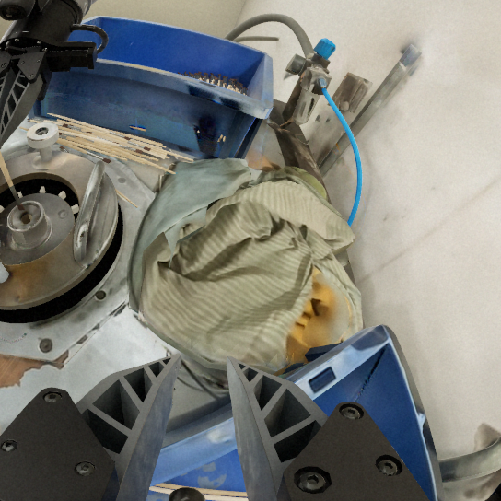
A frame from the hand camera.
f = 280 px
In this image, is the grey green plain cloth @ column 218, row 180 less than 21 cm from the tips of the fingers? no
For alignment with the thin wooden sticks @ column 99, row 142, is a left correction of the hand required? yes
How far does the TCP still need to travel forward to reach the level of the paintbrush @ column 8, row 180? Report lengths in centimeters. roughly 11.5 cm
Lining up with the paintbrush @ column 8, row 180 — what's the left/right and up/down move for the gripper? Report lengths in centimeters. 18.7 cm to the left; 10.6 cm up
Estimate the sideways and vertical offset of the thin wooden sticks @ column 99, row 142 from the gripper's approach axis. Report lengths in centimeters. 16.4 cm to the left; 18.3 cm up
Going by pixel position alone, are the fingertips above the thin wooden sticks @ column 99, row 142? no
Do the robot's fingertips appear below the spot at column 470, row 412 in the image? no
